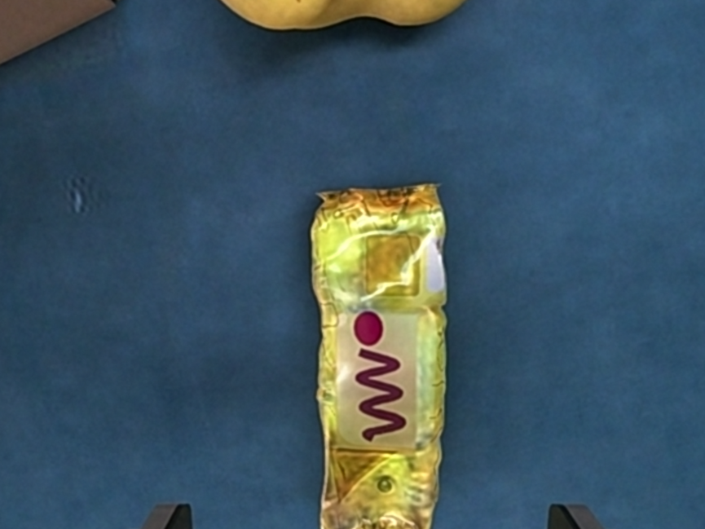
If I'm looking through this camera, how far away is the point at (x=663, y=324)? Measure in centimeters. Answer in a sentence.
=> The distance from the camera to the point at (x=663, y=324) comes out to 22.8 centimeters.
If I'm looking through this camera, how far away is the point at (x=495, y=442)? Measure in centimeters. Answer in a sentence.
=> The distance from the camera to the point at (x=495, y=442) comes out to 24.3 centimeters.
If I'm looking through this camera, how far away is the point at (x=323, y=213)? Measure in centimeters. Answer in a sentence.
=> The distance from the camera to the point at (x=323, y=213) comes out to 17.6 centimeters.
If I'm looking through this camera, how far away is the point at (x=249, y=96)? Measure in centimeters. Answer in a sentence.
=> The distance from the camera to the point at (x=249, y=96) comes out to 20.8 centimeters.
